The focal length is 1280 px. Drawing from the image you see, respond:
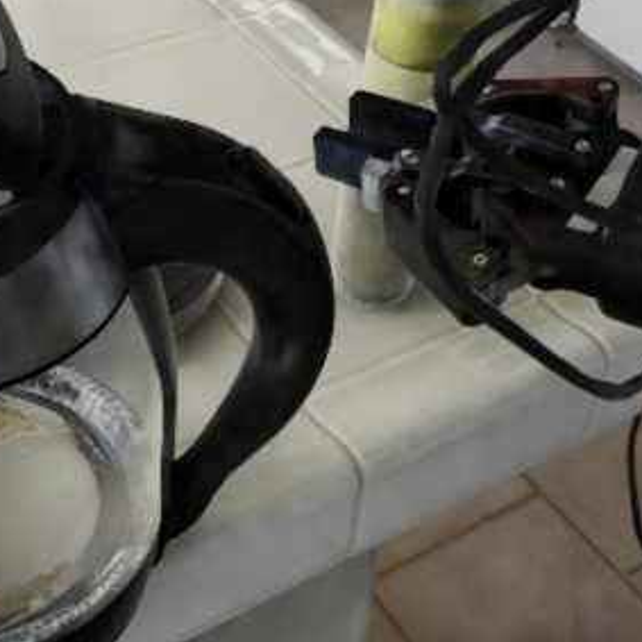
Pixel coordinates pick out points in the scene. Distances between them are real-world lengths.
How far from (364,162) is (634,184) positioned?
0.111 metres

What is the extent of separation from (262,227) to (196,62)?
1.421 ft

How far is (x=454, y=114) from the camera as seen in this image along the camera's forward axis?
32.5cm

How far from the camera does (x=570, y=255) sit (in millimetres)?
454

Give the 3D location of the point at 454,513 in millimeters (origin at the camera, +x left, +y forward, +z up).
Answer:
(-182, 1749, -263)

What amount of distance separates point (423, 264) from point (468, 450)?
0.568 feet

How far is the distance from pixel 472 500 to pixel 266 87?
3.531 feet

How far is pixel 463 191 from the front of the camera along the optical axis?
0.482 metres

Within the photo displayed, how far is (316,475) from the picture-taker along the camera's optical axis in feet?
1.861

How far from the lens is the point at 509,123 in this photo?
49.7 centimetres

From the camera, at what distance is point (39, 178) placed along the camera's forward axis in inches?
14.88

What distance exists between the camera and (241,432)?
0.480 metres

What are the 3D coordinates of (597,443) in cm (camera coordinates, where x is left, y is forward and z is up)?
(-40.2, 186.9, -17.8)

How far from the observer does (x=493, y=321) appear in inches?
14.32

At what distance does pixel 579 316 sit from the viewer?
2.183 feet

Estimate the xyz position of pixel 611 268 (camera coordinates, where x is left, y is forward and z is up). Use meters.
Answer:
(-0.102, 0.450, 0.018)
